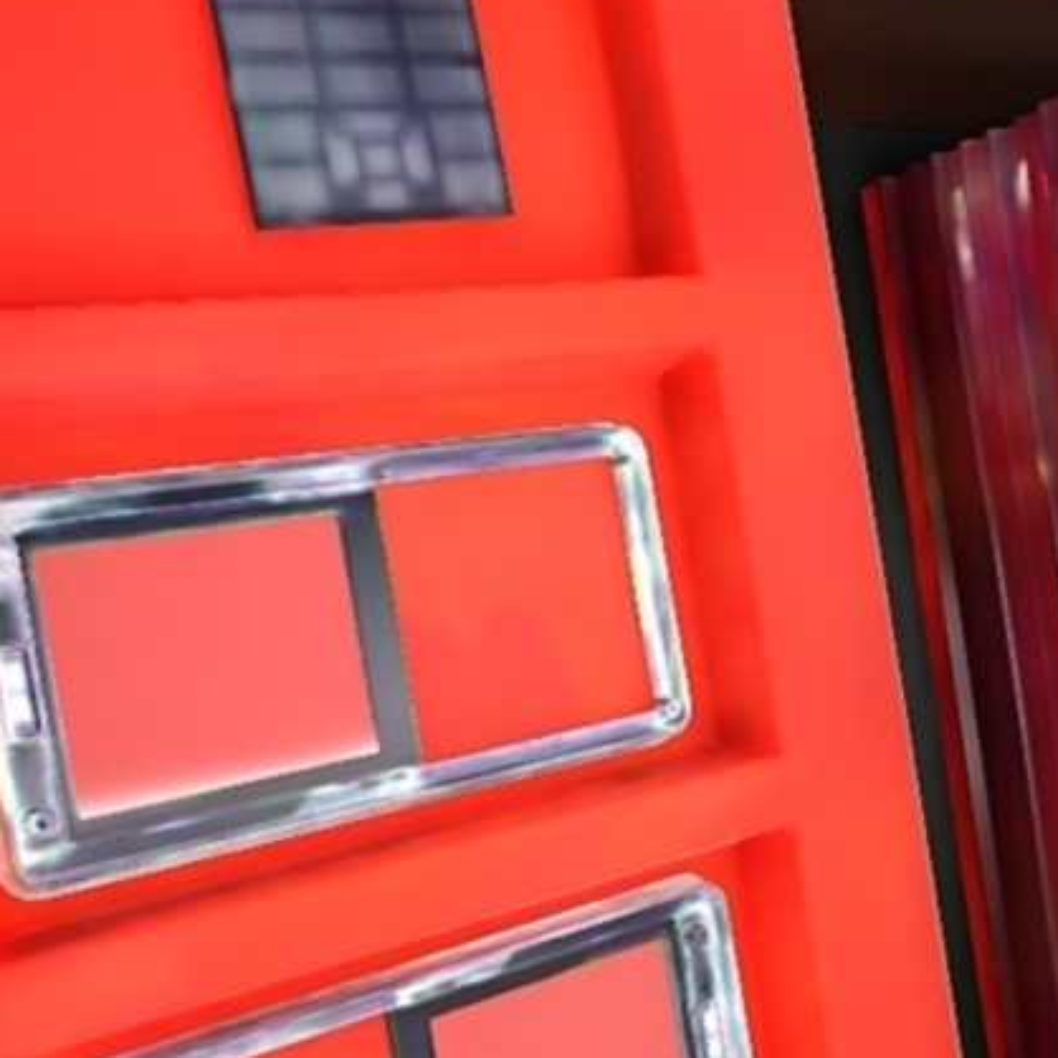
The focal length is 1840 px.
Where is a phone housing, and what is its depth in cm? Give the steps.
Pixel: (226, 649)
Edge pixels: (281, 458), (347, 822)
Apparent size = sqrt((347 - 281)^2 + (822 - 458)^2) = 370 px
Physical size ≈ 5.6 cm
Depth = focal length * physical size / apparent size = 1840 * 5.6 / 370 = 27.8 cm
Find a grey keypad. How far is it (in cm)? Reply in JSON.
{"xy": [353, 49], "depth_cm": 29.5}
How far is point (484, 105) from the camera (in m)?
0.310
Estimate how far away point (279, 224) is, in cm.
28.4
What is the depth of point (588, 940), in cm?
30.9
